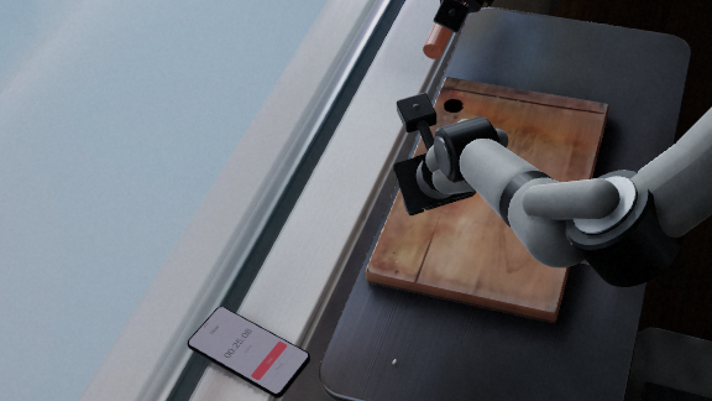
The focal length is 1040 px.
The smartphone is approximately 7 cm in width.
